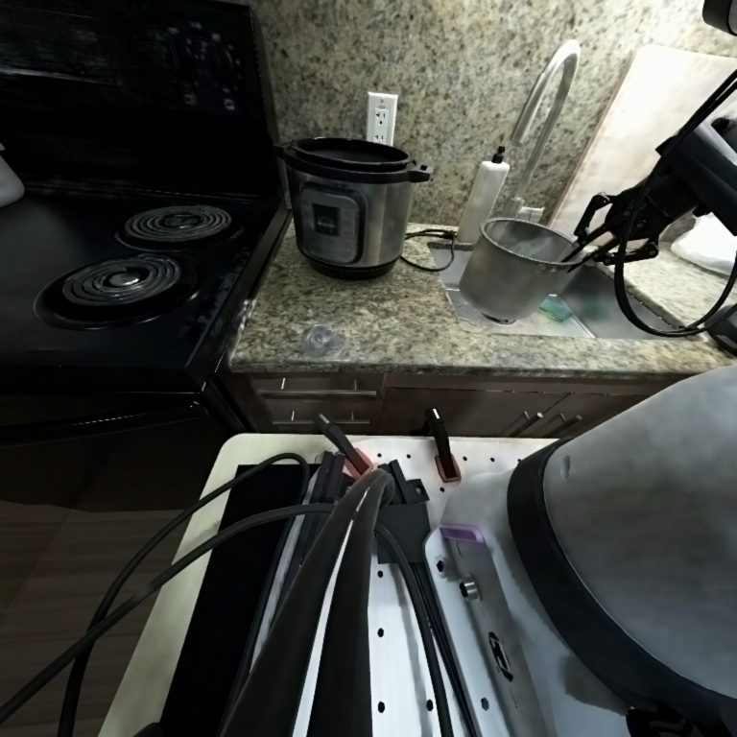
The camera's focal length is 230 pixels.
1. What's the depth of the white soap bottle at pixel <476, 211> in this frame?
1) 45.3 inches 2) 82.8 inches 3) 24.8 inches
3) 24.8 inches
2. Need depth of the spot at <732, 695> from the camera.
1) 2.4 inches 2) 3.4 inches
2) 3.4 inches
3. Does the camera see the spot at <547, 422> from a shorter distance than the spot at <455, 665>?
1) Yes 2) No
2) No
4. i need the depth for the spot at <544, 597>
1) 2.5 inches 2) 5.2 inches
2) 5.2 inches
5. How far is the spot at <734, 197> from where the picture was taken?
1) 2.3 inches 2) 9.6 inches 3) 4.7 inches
2) 9.6 inches
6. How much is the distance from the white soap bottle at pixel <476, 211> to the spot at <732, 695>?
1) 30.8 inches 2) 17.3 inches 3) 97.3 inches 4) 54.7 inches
1) 30.8 inches
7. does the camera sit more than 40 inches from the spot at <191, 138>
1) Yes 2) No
2) No
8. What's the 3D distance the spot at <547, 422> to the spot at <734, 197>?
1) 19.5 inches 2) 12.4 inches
1) 19.5 inches
